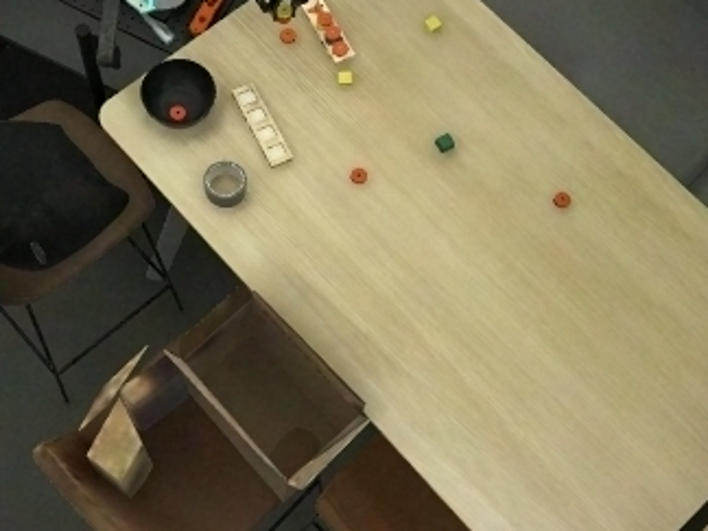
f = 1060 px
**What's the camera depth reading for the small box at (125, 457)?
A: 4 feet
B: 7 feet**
B

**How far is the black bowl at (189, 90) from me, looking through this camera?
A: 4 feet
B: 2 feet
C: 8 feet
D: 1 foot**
C

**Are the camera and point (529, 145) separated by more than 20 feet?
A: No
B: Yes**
A

